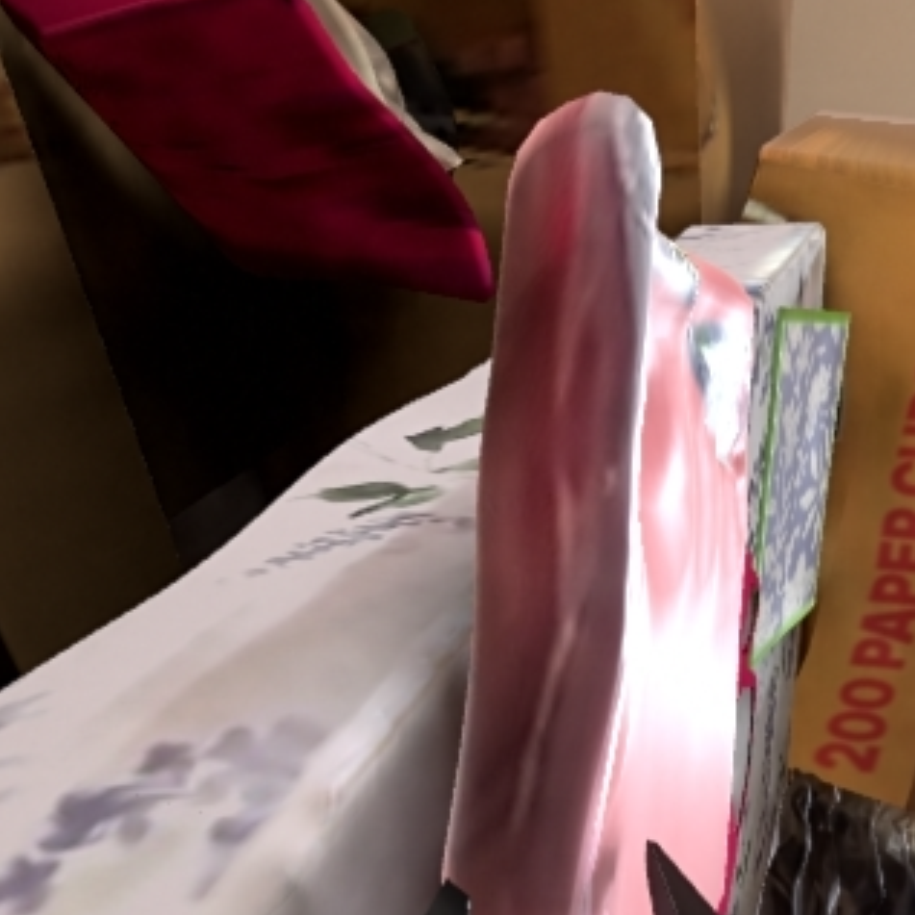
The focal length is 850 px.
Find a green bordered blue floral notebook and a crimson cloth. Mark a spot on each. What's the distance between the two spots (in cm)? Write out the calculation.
Green bordered blue floral notebook: at (821, 376), depth: about 53.9 cm
Crimson cloth: at (287, 194), depth: about 49.0 cm
Gap across the image: about 34.2 cm
Depth gap = 53.9 - 49.0 = 4.9 cm
Straight-line distance = sqrt(gap across the image^2 + depth gap^2) = sqrt(34.2^2 + 4.9^2) = 34.5 cm
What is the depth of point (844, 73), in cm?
113.5
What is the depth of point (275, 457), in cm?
107.5
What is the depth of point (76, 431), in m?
0.642
